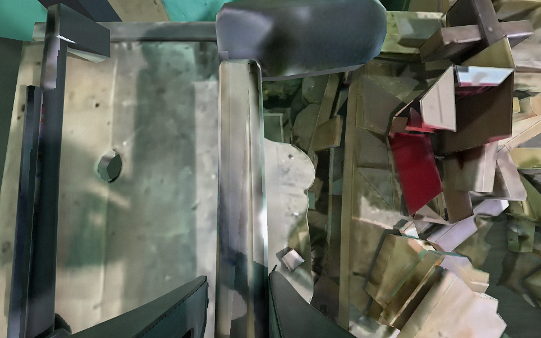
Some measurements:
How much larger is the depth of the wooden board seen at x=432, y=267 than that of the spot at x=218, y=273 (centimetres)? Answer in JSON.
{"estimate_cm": 11.6}
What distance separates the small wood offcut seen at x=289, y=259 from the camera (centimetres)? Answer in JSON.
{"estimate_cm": 26.0}
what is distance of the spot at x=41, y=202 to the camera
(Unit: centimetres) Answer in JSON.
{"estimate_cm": 11.4}
